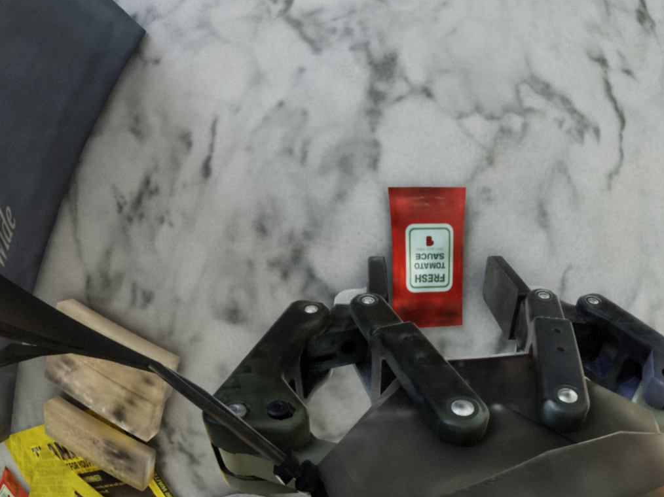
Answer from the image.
Q: The wooden block at (101, 388) or the spot at pixel (636, 384), which one's closer? Reply in plain English.
A: The spot at pixel (636, 384) sits closer.
Q: Estimate depth: the red sachet at (10, 488). Reply in plain English.
A: 19.5 cm or so.
Q: What distance is there between the red sachet at (10, 488) and the spot at pixel (636, 384)? Reply in plain English.
A: ~41.4 cm
Q: Okay, how far behind the spot at pixel (399, 403) does the spot at pixel (386, 119) sit? Reply in plain English.
A: Around 8.7 cm, I think.
Q: How far from the camera would you say the spot at pixel (56, 97) is? Reply in plain English.
A: Its depth is about 14.1 cm.
Q: how far the wooden block at (101, 388) from the spot at pixel (386, 119)
Reply in plain English.
A: Estimated: 19.9 cm.
Q: How far away does the spot at pixel (245, 350) sit from the point where this was shot? Reply in plain English.
A: The depth is 17.9 cm.
